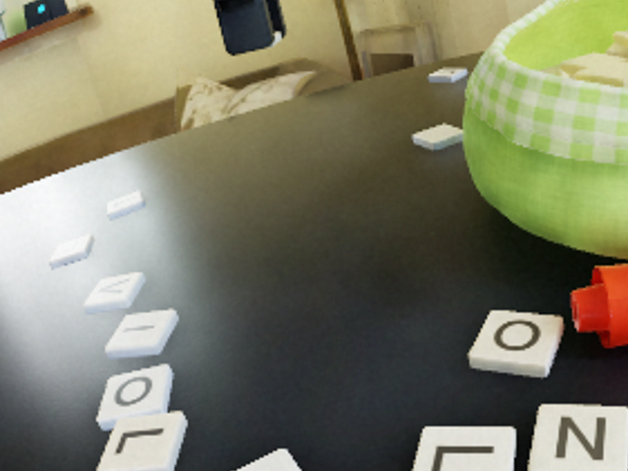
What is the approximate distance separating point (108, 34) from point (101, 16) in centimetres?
5.5

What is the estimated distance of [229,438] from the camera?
13.4cm

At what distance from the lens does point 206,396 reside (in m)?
0.150

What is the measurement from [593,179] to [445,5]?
1202mm

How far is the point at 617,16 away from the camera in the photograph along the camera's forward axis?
0.797ft

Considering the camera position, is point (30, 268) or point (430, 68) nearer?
point (30, 268)

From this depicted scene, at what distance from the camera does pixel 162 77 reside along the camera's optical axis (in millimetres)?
1687

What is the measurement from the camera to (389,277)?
17.9 centimetres

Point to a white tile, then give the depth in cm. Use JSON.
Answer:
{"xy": [148, 327], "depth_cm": 18.0}

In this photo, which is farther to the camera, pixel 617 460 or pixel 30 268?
pixel 30 268

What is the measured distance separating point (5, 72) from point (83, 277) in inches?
63.83

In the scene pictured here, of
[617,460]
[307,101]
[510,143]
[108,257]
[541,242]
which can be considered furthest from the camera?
[307,101]

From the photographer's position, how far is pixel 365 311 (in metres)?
0.167

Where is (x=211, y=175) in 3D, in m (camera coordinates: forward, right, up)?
(0.309, -0.052, 0.031)

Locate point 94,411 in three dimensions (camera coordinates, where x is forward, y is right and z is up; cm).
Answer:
(15.5, -5.9, -4.7)

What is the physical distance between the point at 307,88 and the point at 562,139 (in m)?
1.216

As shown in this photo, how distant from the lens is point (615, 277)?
0.121 meters

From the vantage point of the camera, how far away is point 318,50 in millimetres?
1761
